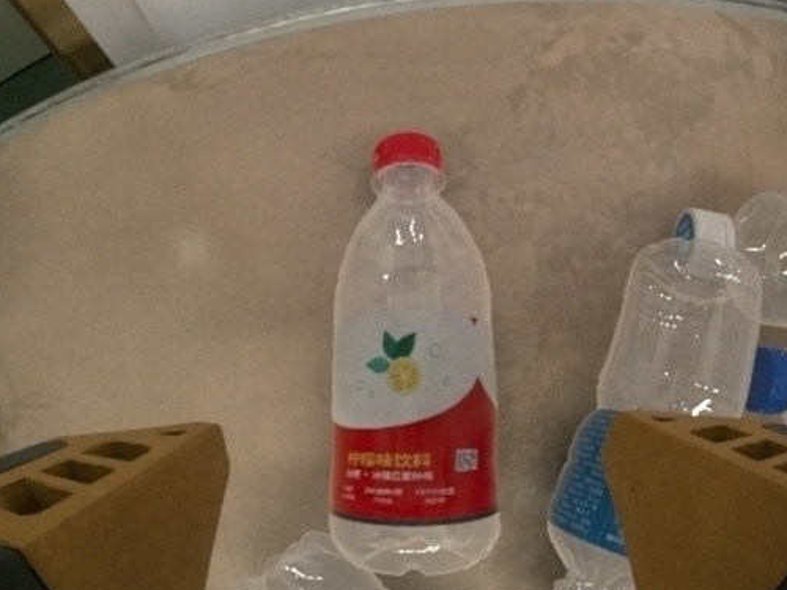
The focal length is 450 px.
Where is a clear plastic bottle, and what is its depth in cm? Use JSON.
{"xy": [389, 444], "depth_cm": 12.8}
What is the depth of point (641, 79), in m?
0.24
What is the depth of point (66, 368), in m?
0.22
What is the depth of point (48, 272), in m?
0.24
